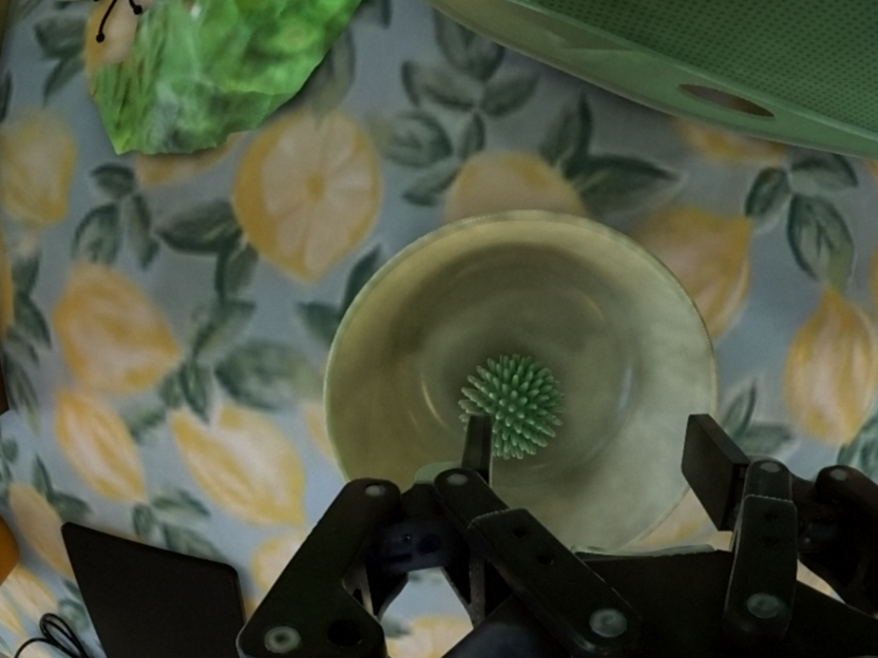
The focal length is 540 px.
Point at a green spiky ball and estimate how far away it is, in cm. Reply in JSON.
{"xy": [510, 395], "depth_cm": 21.0}
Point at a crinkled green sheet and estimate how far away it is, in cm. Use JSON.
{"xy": [229, 27], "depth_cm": 19.3}
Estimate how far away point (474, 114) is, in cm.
22.0
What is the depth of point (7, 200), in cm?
21.3
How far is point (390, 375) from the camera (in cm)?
23.3
